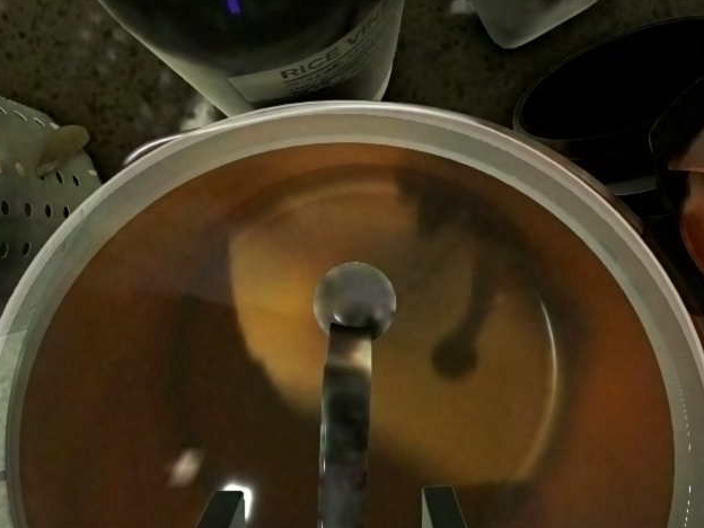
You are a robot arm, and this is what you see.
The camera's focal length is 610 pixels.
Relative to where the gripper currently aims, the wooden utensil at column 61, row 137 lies 5.0 inches to the left and 4.4 inches up.
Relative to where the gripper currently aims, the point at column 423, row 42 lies 1.6 inches to the right and 6.3 inches up.
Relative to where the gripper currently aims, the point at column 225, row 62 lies 1.1 inches to the left and 4.5 inches up.
